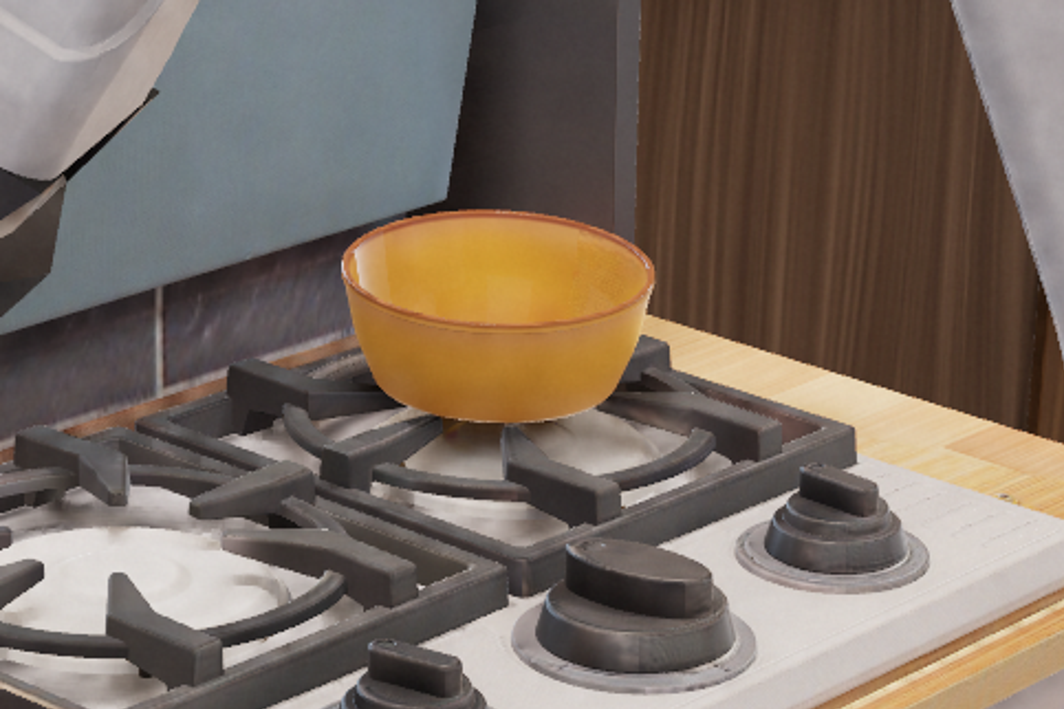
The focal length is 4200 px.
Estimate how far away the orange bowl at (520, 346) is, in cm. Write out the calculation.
Actual span ≈ 7.6 cm
Edges: (352, 315), (645, 315)
Apparent span = 645 - 352 = 293 px
Depth = focal length × actual span / apparent span = 4200 × 7.6 / 293 = 108.9 cm
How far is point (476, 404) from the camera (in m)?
1.077
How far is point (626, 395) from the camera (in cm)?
111.0
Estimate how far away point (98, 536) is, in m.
1.033
